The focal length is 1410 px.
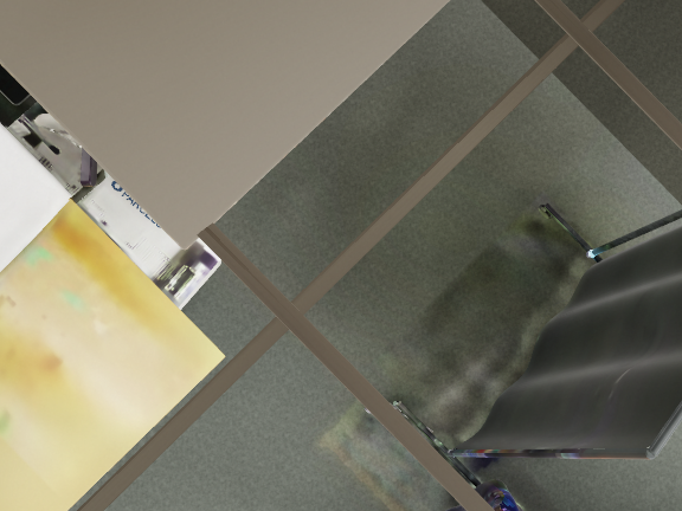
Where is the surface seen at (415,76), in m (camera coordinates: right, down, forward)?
(0.254, -0.617, 4.857)

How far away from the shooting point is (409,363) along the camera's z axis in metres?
4.721

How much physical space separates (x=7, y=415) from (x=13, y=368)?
129 mm

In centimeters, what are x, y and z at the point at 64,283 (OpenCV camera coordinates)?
(-76.1, 7.7, 390.6)

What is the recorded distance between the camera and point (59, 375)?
3.871 metres

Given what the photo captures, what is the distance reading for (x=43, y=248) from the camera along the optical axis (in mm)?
3911

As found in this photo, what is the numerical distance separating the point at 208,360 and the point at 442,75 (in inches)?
58.88

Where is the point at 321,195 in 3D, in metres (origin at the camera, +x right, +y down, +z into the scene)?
(-0.066, -0.201, 4.761)

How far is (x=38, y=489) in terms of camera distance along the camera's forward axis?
382.4 cm

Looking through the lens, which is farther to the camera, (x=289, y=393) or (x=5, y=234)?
(x=289, y=393)

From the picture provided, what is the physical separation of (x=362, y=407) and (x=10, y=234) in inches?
54.11

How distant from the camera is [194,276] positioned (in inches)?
165.40

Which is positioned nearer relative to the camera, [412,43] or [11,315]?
[11,315]

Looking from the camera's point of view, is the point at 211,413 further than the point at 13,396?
Yes

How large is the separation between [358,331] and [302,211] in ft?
1.462

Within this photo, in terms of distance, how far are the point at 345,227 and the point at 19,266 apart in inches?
49.16

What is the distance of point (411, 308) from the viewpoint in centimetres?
474.7

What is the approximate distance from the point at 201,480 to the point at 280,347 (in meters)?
0.503

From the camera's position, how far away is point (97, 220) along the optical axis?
4.189 metres

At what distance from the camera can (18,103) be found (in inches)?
155.10

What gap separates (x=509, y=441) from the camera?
401.6 cm
